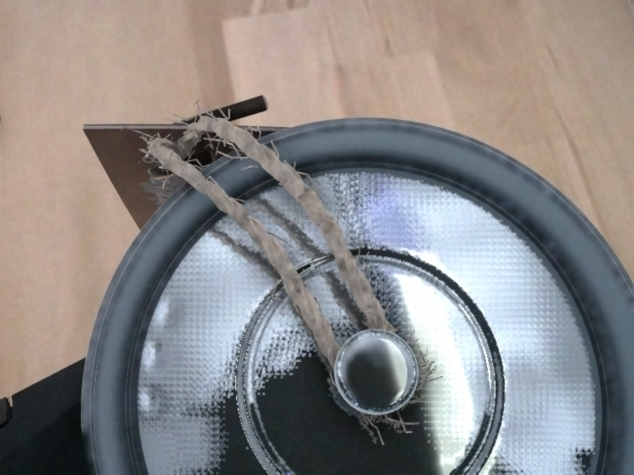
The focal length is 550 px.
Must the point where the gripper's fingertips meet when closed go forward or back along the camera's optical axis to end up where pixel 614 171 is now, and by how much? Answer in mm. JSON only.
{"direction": "forward", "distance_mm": 123}

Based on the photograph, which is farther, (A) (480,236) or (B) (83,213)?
(B) (83,213)

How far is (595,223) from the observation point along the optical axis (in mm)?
227

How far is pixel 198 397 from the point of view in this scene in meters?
0.078

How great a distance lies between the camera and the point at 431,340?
81 millimetres

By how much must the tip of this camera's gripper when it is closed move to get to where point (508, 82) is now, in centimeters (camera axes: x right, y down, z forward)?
(7.8, -9.4, 13.6)

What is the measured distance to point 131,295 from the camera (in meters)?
0.078

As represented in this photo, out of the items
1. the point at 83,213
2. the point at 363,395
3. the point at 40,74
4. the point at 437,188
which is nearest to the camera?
the point at 363,395

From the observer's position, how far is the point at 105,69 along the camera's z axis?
0.249 meters

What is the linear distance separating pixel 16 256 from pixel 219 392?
0.588ft

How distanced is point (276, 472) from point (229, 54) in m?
0.213

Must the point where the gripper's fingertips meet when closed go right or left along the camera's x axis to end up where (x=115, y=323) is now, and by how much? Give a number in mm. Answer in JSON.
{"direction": "left", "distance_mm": 35}

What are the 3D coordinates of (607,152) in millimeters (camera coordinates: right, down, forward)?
(124, -37, 237)

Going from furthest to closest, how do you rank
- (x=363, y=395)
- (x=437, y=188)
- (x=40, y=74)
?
(x=40, y=74) → (x=437, y=188) → (x=363, y=395)

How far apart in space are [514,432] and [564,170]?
183mm

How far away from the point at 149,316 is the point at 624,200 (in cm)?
21.4

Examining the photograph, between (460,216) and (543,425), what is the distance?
33 millimetres

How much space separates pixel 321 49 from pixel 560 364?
204 mm

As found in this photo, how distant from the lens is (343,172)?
9.0cm

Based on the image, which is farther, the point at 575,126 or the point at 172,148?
the point at 575,126

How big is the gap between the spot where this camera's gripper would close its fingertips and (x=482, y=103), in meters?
0.170

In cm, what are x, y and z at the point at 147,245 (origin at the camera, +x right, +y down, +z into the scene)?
(-2.4, 0.1, 7.7)

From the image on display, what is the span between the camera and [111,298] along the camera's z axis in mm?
74

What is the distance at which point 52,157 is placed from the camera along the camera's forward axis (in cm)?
23.5

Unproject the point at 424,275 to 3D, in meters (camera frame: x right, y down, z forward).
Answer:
(0.016, 0.006, 0.085)

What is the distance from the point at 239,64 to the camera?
9.83 inches

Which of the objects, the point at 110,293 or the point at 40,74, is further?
the point at 40,74
